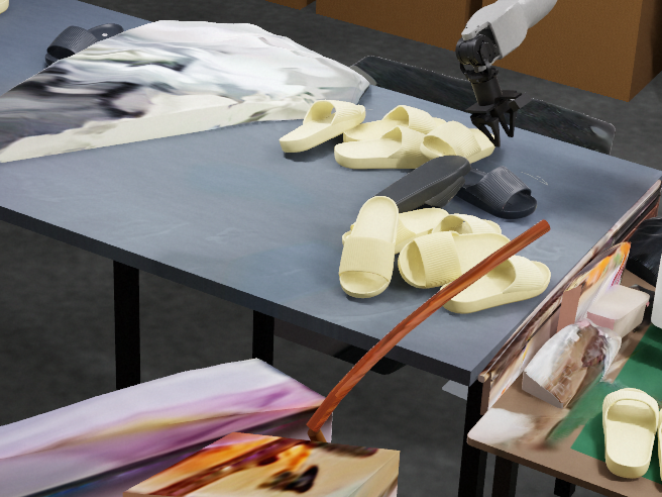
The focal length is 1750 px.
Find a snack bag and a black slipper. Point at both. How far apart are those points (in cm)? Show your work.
Snack bag: at (601, 273), depth ≈ 358.5 cm
Black slipper: at (514, 195), depth ≈ 388.2 cm
Offset across the image ≈ 22.5 cm
Depth offset = 388.2 − 358.5 = 29.7 cm
Straight-line distance = √(offset across the image² + depth offset²) = √(22.5² + 29.7²) = 37.3 cm
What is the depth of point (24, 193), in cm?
380.2
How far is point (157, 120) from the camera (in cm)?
404.4
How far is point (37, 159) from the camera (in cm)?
394.2
